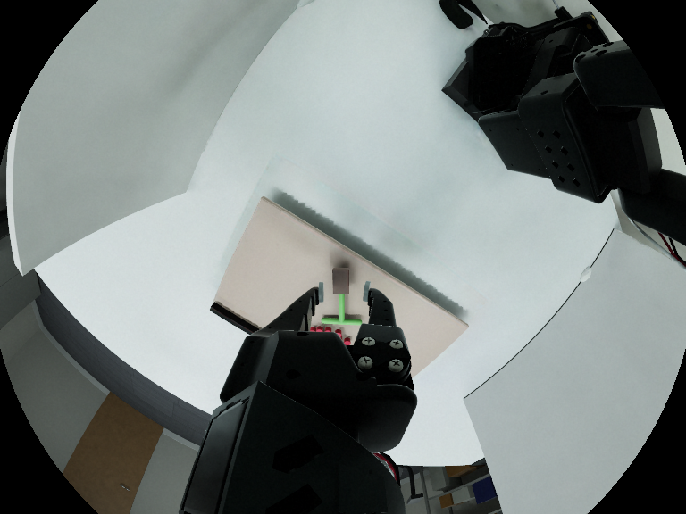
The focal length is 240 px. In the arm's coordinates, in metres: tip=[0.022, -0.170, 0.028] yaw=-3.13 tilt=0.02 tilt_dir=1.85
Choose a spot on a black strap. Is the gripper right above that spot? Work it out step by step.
Black strap: at (464, 22)
Going straight down, the gripper lands at: (344, 282)
Error right in the picture ≈ 0.089 m
Error up in the picture ≈ 0.204 m
Picture right, in the arm's axes = (cos(yaw), sin(yaw)) = (cos(-3.13), sin(-3.13)) = (-1.000, -0.012)
Picture up, in the arm's axes = (-sin(yaw), cos(yaw)) = (0.012, -1.000)
Move = error right × picture right + error up × picture up = 0.089 × (-1.000, -0.012) + 0.204 × (0.012, -1.000) = (-0.087, -0.205) m
New position = tip + move = (0.022, -0.170) + (-0.087, -0.205) = (-0.065, -0.375) m
Length of the move = √((-0.087)² + (-0.205)²) = 0.223 m
Lined up (within 0.02 m)? 0.223 ≥ 0.02, so no
